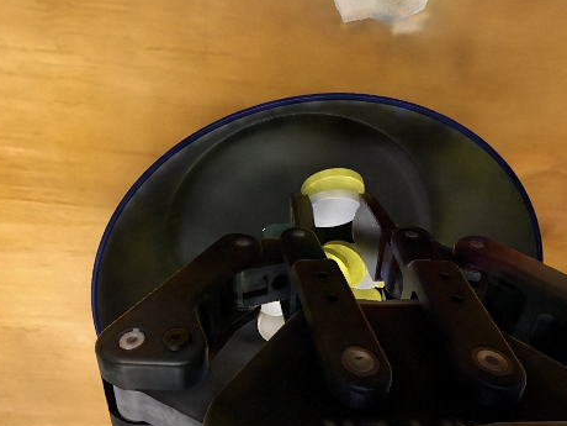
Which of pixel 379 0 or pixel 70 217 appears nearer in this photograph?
pixel 379 0

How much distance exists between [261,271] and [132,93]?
0.353 ft

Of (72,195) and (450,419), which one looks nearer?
(450,419)

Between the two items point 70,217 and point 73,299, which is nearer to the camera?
point 70,217

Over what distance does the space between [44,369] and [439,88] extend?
0.902 feet

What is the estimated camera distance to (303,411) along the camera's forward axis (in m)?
0.071

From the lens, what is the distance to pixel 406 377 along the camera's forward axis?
0.079m

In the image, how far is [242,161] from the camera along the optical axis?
18.5cm

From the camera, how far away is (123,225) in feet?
0.454

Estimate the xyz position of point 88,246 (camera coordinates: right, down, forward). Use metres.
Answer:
(-0.105, 0.018, 0.202)

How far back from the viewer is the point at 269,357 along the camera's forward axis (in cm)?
8.2

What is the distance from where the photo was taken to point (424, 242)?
12.5 cm

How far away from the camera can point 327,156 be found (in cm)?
18.7

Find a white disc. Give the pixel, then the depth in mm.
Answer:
(340,209), 168 mm

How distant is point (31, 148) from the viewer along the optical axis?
17.8 centimetres

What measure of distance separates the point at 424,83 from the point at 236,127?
0.300ft

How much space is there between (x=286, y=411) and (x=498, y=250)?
0.086 m

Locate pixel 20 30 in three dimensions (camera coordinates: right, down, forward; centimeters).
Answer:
(-11.0, -7.6, 15.7)

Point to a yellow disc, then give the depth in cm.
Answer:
(316, 180), 15.7 cm
